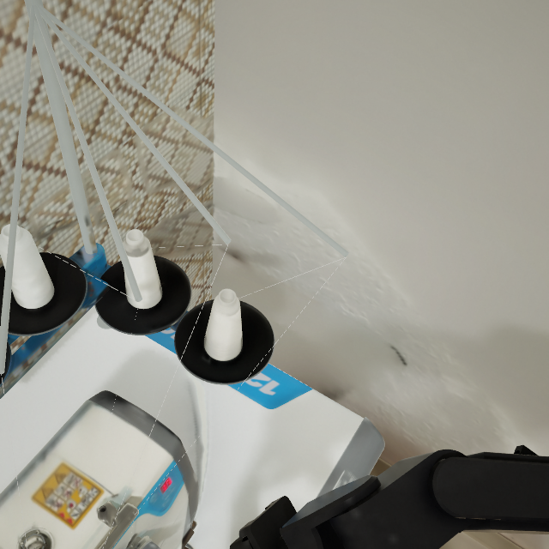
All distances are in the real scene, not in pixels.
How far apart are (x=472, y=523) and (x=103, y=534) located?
34.7 cm

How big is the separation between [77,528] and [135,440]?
0.100 m

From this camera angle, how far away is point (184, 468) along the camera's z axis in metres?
0.750

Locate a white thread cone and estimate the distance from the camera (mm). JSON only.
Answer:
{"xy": [226, 308], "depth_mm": 790}

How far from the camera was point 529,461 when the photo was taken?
53.9cm

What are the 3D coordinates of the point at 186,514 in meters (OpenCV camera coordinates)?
(-0.105, 0.286, 0.815)

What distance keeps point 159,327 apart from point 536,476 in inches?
20.66

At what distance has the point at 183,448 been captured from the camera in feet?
2.432

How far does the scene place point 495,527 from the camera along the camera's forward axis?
0.510 metres

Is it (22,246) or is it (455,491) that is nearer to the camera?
(455,491)

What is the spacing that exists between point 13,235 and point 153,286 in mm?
412

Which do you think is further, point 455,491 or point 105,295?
point 105,295

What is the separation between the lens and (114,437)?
70.9cm

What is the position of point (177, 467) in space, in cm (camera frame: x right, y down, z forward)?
(-10.4, 20.5, 72.9)

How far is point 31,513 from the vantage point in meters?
0.656

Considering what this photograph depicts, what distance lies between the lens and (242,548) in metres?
0.533

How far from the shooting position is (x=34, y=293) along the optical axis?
84.1 centimetres
